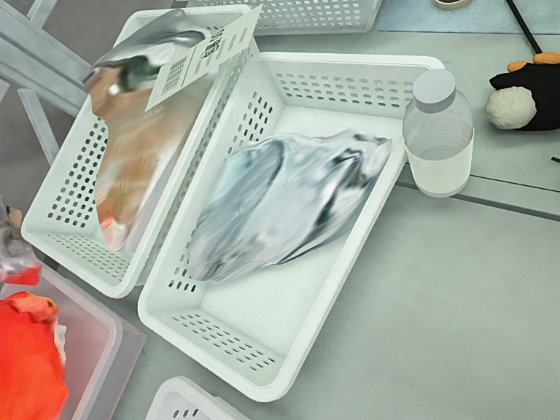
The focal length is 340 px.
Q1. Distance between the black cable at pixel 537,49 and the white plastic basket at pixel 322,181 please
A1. Around 30.7 cm.

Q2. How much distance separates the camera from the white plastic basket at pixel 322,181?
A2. The camera is 43.0 cm from the white plastic basket at pixel 322,181.

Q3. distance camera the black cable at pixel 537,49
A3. 41.9 cm from the camera.

